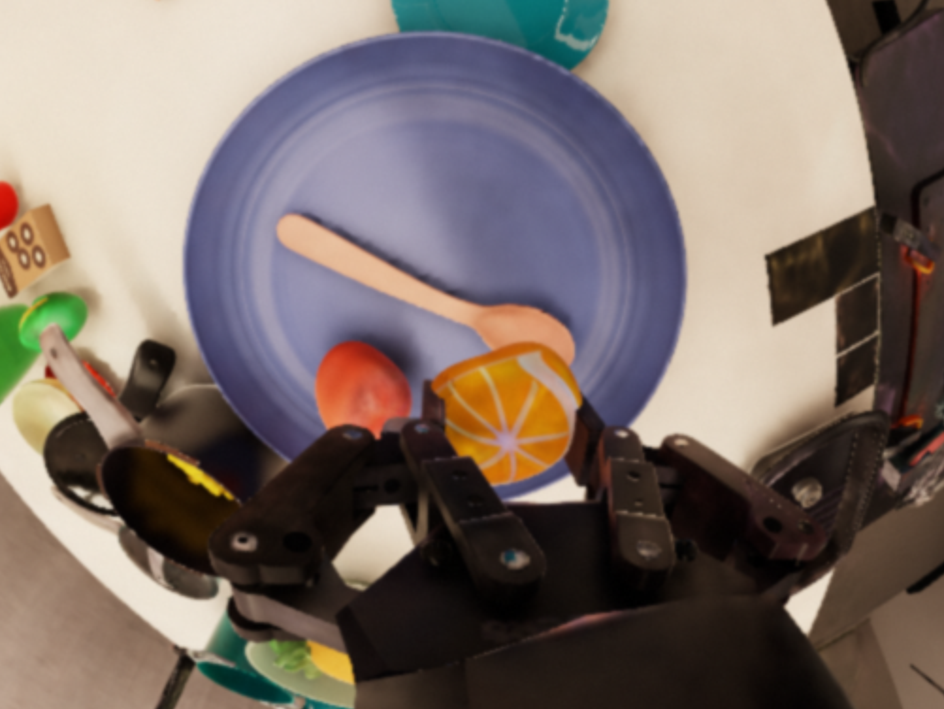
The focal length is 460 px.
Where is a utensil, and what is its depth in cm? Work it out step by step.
Location: (325, 242)
Endpoints: (277, 236), (574, 352)
Size in the image = √((574 − 277)² + (352 − 236)²) = 319 px
True size ≈ 16.6 cm
Depth = focal length × true size ÷ size in the image = 460 × 16.6 ÷ 319 = 23.9 cm
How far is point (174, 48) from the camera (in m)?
0.195
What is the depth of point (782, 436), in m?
0.260
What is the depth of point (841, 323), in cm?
21.9
